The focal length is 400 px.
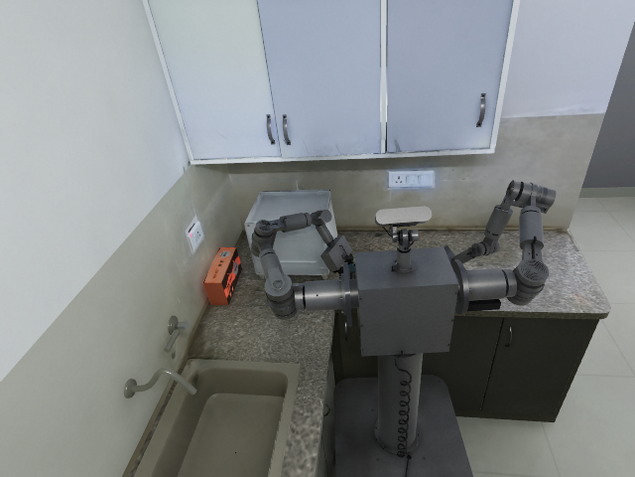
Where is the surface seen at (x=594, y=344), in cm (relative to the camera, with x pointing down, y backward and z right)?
(66.1, -250.7, 173.4)

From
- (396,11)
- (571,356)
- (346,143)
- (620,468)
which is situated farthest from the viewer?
(620,468)

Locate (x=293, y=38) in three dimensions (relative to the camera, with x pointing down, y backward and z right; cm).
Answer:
(-67.8, -136.1, -8.3)

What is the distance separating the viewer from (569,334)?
1732 mm

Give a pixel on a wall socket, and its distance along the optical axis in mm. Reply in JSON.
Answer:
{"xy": [194, 236], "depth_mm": 1702}

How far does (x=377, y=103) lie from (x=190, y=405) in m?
1.308

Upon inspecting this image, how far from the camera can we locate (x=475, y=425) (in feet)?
7.082

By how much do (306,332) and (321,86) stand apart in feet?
3.157

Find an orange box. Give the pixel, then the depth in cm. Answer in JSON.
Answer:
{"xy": [224, 257], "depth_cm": 190.3}

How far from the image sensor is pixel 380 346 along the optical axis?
127.5 cm

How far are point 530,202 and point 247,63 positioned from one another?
108.3 centimetres

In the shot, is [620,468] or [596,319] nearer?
[596,319]

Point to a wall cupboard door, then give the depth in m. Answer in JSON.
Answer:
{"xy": [310, 86], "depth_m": 1.449}

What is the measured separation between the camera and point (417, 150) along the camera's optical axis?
155.0cm

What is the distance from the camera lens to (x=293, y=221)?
1.507 m

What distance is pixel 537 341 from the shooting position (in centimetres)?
177.9

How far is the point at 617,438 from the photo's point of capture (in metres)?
2.036

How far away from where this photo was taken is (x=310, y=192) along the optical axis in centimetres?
196.6

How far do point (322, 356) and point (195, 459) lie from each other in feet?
1.911

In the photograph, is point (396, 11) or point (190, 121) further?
point (190, 121)
